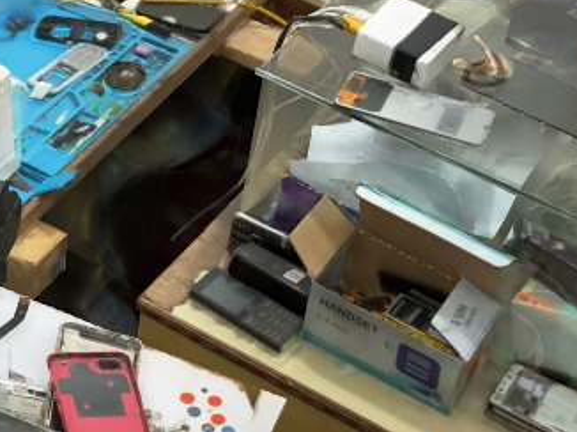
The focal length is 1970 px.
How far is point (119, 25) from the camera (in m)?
2.654
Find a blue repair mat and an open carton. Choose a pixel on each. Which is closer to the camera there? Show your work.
Blue repair mat: pixel (4, 43), depth ≈ 264.2 cm
Open carton: pixel (459, 308), depth ≈ 212.2 cm
Depths: 212.2 < 264.2
Closer: open carton
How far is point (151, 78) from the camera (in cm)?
257.5
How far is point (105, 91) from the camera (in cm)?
255.6
